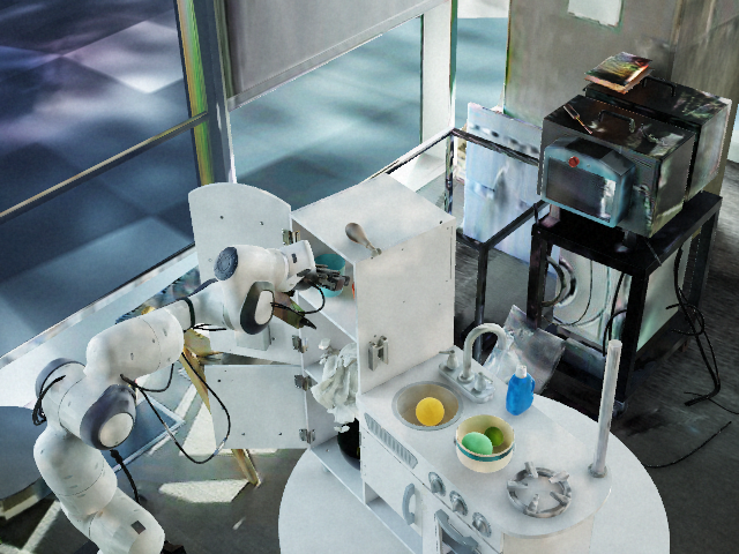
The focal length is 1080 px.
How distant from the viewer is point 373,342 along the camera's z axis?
2468 mm

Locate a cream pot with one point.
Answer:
(478,464)

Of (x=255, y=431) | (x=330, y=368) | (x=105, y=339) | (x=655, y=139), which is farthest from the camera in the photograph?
(x=655, y=139)

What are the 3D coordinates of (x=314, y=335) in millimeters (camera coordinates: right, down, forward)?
(-137, 146, 2709)

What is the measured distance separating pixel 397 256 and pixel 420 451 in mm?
431

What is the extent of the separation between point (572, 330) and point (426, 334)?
5.594 feet

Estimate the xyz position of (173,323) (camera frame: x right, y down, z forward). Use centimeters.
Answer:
(-36.8, 8.8, 204.0)

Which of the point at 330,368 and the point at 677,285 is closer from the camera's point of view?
the point at 330,368

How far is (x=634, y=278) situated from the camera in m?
3.696

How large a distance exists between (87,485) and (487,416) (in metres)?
0.852

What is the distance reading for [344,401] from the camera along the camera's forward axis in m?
2.622

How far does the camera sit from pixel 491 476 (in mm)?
2316

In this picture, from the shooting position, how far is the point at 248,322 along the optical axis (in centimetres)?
216.9

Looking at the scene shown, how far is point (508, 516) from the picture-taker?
2.225m

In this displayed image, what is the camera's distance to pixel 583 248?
3.778 m

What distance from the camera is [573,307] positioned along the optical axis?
4092 millimetres

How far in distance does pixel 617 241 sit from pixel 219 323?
1.968m

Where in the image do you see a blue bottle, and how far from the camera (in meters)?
[525,387], 2.418 meters

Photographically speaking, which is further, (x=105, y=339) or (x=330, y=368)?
(x=330, y=368)
